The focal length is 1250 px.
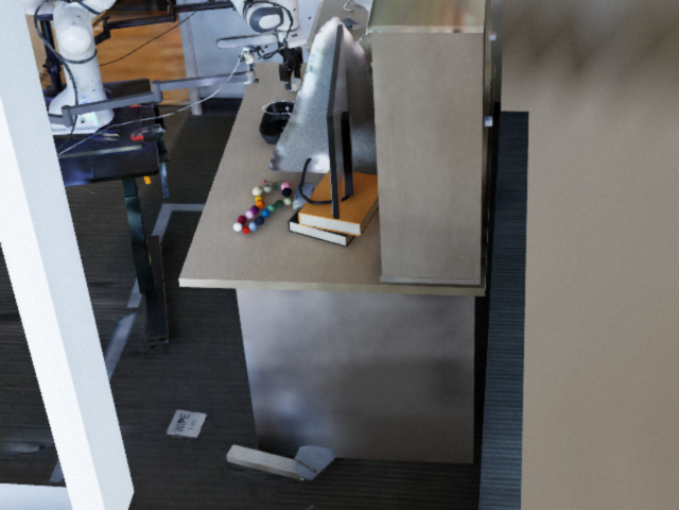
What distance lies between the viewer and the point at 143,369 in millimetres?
4238

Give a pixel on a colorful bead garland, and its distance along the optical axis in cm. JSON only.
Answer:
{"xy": [288, 192], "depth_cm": 367.2}

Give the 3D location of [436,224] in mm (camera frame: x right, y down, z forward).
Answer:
(249, -78, 3207)

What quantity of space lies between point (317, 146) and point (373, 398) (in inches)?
30.00

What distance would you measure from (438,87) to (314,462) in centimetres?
135.3

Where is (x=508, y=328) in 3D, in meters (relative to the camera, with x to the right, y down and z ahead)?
(0.582, 0.253, 4.295)

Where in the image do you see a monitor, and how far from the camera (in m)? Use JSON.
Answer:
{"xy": [337, 96], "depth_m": 3.280}

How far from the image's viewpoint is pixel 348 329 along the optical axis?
11.606 ft

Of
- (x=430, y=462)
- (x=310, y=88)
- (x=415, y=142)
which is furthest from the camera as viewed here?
(x=430, y=462)

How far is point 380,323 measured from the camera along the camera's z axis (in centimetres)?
351.0

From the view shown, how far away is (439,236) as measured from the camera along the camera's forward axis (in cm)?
322.8

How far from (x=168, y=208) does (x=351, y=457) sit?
1.58m

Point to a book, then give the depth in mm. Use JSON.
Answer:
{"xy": [337, 236], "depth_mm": 3470}

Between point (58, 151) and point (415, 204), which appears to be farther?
point (58, 151)

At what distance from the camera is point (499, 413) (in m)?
3.97

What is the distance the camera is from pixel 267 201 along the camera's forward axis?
367.7 cm

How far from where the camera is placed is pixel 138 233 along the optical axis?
14.082 ft

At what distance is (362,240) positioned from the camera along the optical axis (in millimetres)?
3495

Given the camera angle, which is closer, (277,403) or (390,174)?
(390,174)

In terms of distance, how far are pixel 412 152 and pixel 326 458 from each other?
3.794ft
